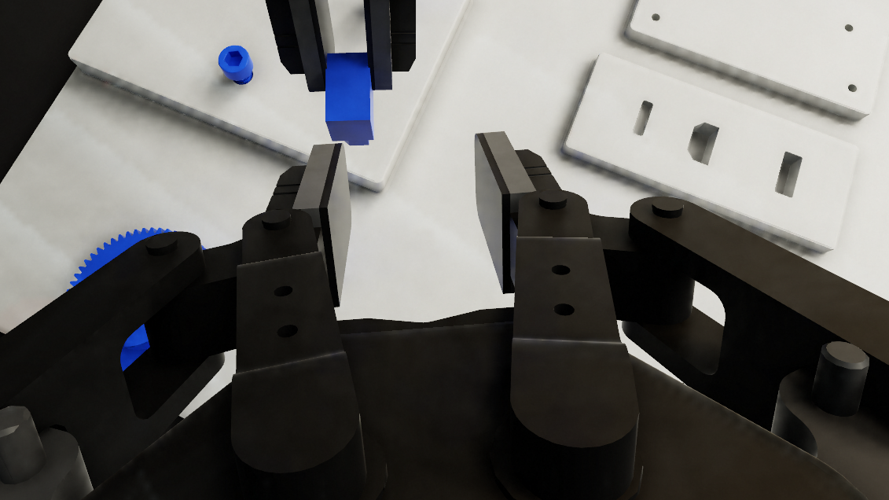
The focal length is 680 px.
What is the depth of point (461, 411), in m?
0.08
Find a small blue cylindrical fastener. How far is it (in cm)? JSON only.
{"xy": [233, 55], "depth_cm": 28.3}
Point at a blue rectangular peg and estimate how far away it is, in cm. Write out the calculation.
Position in the image: (343, 68)
Edges: (325, 98), (373, 98)
Apparent span = 373 − 325 = 48 px
Real span ≈ 1.4 cm
Distance = focal length × real span ÷ apparent span = 680 × 1.4 ÷ 48 = 19.8 cm
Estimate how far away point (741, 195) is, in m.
0.28
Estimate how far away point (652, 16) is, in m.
0.31
